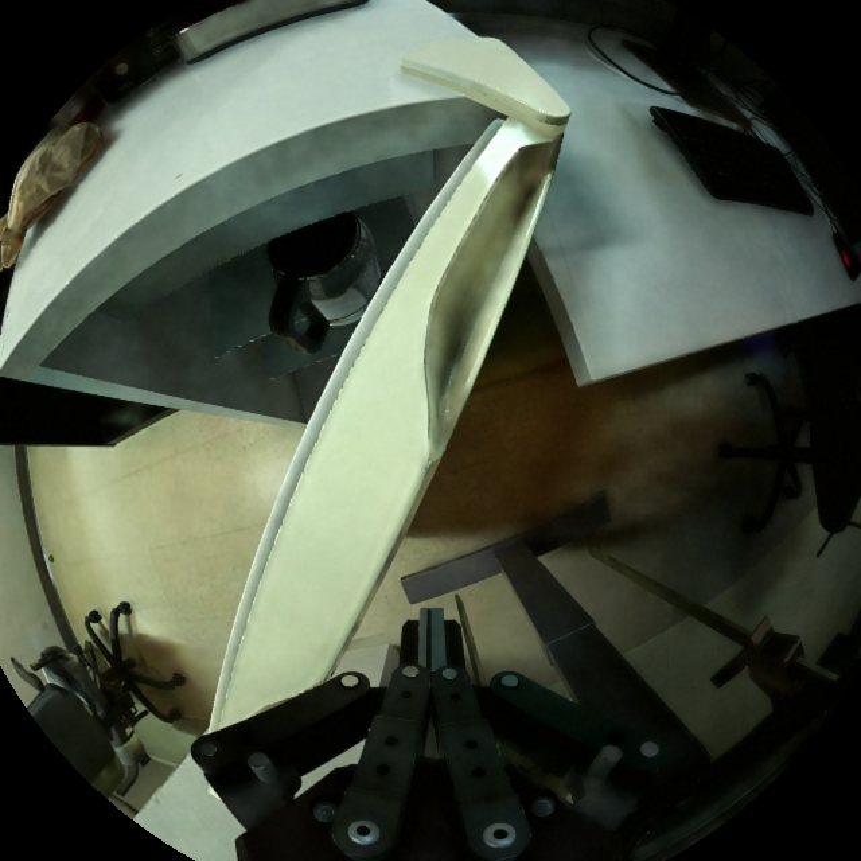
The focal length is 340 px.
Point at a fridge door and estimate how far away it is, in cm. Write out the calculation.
Pixel: (443, 310)
Edges: (319, 402), (441, 458)
Span in pixels = √((441 - 319)² + (458 - 402)²) = 134 px
Real span ≈ 4.9 cm
Distance = focal length · real span / span in pixels = 340 · 4.9 / 134 = 12.4 cm
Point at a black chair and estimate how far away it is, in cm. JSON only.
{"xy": [751, 525], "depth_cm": 85.0}
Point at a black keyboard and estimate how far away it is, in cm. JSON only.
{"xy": [708, 171], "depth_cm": 23.1}
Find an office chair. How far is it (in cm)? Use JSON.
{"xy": [116, 649], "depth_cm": 77.6}
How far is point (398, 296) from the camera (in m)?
0.111
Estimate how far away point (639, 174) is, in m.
0.250
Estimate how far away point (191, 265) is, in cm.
26.5
